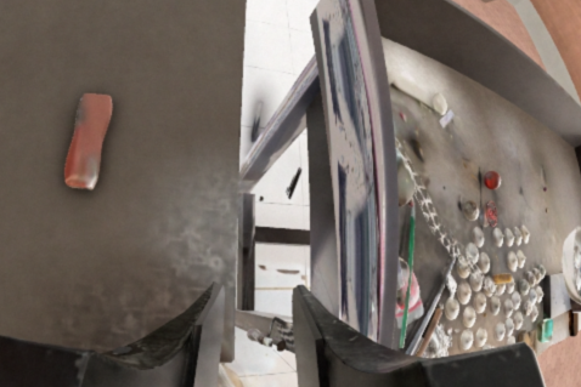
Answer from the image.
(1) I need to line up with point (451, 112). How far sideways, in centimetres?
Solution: 29.0 cm right
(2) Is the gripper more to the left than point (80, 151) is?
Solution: no
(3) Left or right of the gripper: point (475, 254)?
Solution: right
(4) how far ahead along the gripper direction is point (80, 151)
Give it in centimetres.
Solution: 11.6 cm
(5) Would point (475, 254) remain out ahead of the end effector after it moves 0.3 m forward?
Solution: no
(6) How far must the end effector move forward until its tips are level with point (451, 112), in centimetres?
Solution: 32.9 cm
